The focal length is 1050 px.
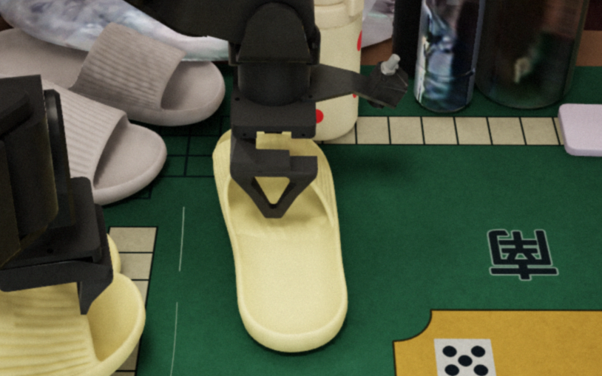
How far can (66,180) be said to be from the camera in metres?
0.616

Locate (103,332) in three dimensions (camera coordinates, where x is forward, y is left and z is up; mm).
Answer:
(761, 143, -104)

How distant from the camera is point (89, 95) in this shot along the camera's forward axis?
100.7 centimetres

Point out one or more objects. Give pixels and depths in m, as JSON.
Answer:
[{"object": "clear water bottle", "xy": [455, 12], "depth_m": 0.940}]

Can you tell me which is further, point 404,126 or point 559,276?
point 404,126

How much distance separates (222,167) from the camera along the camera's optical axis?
888 millimetres

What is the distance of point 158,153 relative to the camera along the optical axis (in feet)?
3.105

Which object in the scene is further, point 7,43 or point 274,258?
point 7,43

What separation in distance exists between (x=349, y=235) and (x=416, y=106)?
0.192 m

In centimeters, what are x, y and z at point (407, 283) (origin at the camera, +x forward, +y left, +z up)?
(86.1, -8.7, -7.8)

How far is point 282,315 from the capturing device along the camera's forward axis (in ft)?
2.676

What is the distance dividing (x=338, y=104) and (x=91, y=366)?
14.08 inches

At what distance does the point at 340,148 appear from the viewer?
38.77 inches

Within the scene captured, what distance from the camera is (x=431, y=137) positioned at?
0.998 metres

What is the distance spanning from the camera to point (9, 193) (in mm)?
521

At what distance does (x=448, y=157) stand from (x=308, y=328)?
25.6 centimetres

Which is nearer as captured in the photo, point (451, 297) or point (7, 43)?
point (451, 297)

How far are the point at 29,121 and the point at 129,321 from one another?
26.1 cm
